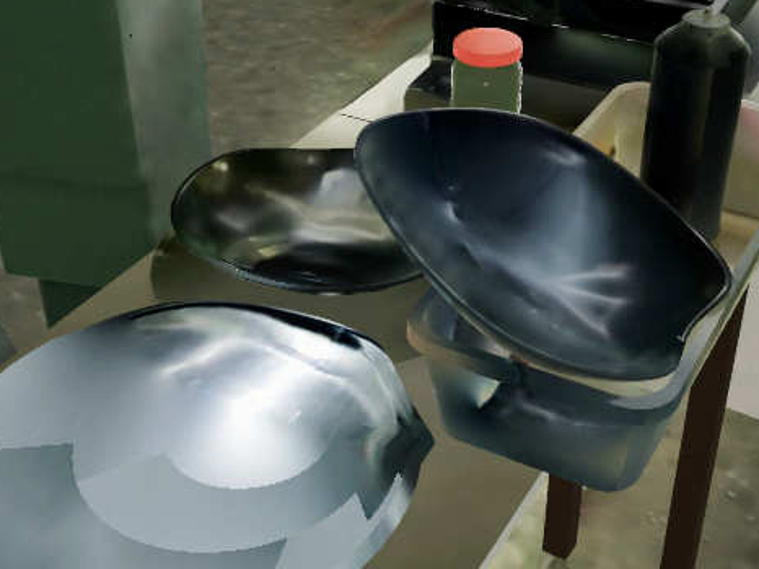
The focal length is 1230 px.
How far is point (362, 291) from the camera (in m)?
0.82
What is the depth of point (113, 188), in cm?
107.1
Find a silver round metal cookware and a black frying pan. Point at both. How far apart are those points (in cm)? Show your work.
Silver round metal cookware: at (228, 418), depth ~ 76.5 cm
Black frying pan: at (484, 232), depth ~ 78.9 cm
Difference in the image plane ~ 19.7 cm
Depth difference = 78.9 - 76.5 = 2.4 cm
Distance = sqrt(difference in the image plane**2 + depth difference**2) = sqrt(19.7**2 + 2.4**2) = 19.8 cm
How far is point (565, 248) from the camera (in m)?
0.80
